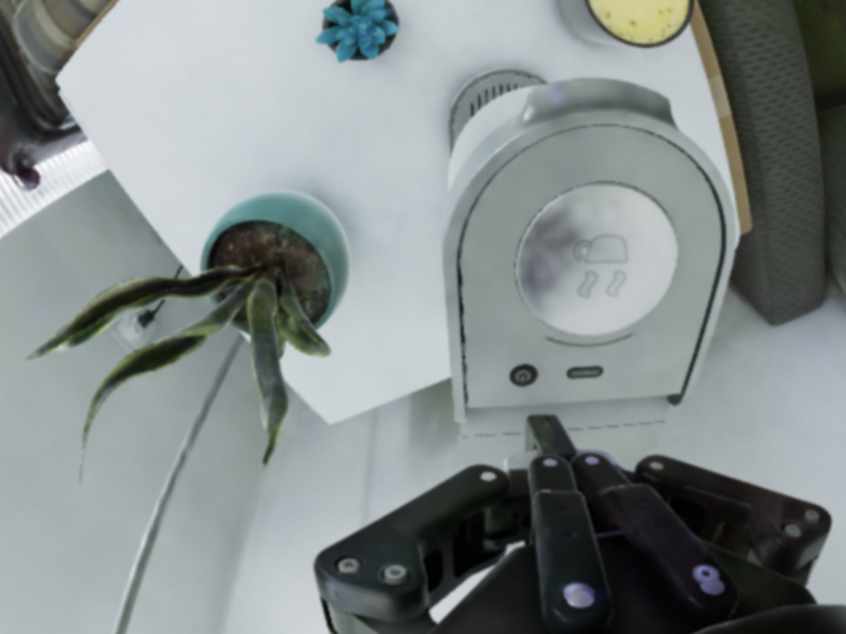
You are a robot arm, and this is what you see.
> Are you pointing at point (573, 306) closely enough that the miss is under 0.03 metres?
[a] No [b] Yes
a
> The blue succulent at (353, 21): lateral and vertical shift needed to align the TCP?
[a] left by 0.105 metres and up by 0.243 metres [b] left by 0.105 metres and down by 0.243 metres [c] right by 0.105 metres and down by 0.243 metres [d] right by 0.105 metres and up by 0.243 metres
a
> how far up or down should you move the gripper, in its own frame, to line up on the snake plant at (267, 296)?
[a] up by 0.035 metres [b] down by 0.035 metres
a
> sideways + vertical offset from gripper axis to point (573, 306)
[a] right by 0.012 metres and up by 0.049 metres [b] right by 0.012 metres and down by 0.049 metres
a
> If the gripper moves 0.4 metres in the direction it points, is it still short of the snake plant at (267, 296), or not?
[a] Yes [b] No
b
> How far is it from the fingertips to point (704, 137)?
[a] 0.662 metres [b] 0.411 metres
b
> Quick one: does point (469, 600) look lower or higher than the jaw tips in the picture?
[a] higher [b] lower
b
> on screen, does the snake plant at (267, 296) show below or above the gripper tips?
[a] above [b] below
a
